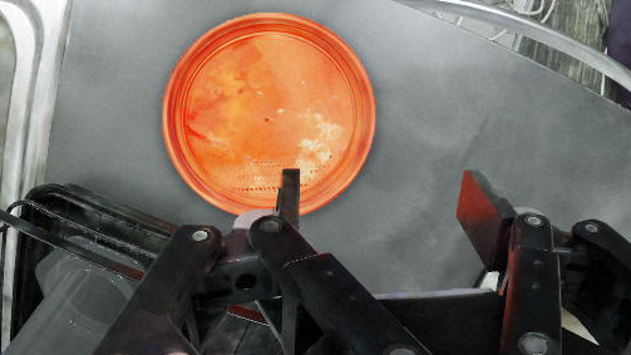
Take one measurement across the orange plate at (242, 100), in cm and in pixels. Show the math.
Real span ≈ 16.0 cm
Edge pixels: (162, 114), (376, 114)
Apparent span = 376 - 162 = 214 px
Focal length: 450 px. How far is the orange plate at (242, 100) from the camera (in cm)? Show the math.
Distance from the camera = focal length × real span / apparent span = 450 × 16.0 / 214 = 33.6 cm
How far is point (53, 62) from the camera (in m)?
0.309
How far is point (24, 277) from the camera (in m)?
0.309
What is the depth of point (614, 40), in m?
1.166
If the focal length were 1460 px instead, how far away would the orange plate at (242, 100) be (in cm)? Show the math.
Distance from the camera = focal length × real span / apparent span = 1460 × 16.0 / 214 = 109.2 cm
